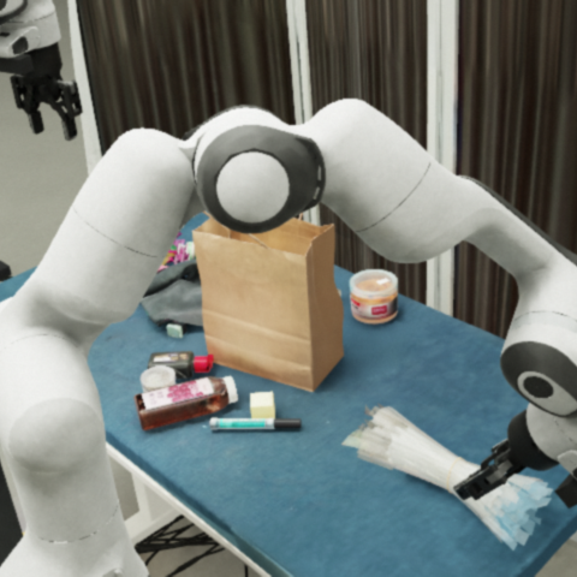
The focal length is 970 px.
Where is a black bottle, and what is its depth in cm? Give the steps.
Pixel: (185, 361)
Edges: (148, 364), (194, 364)
Size in the image = 194 - 148 = 46 px
Real size ≈ 7.6 cm
Depth = focal length × real size / size in the image = 970 × 7.6 / 46 = 160.3 cm
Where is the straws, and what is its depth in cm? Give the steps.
Pixel: (406, 454)
Edges: (370, 420), (540, 522)
Size in the image = √((540 - 370)² + (522 - 420)²) = 198 px
Real size ≈ 26.4 cm
Depth = focal length × real size / size in the image = 970 × 26.4 / 198 = 129.3 cm
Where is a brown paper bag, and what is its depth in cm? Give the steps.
Pixel: (259, 325)
Edges: (201, 301), (342, 301)
Size in the image = 342 - 201 = 141 px
Real size ≈ 22.8 cm
Depth = focal length × real size / size in the image = 970 × 22.8 / 141 = 156.9 cm
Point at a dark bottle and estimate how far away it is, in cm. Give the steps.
Pixel: (148, 410)
Edges: (137, 413), (227, 390)
Size in the image = √((227 - 137)² + (413 - 390)²) = 93 px
Real size ≈ 14.4 cm
Depth = focal length × real size / size in the image = 970 × 14.4 / 93 = 150.2 cm
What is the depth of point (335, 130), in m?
0.946
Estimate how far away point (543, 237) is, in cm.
108.9
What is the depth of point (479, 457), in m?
1.386
